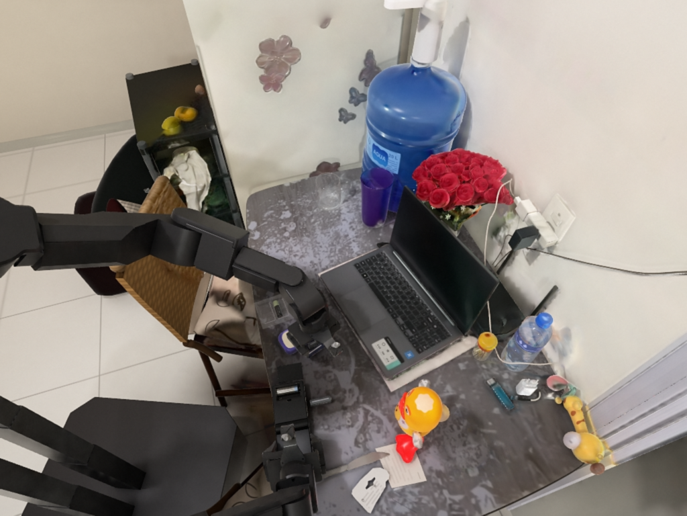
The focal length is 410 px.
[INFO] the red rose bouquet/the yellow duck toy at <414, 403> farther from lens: The red rose bouquet
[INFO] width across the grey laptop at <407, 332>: 0.354 m
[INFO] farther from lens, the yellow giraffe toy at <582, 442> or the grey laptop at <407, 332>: The grey laptop
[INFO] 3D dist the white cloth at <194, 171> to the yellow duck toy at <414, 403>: 1.376 m
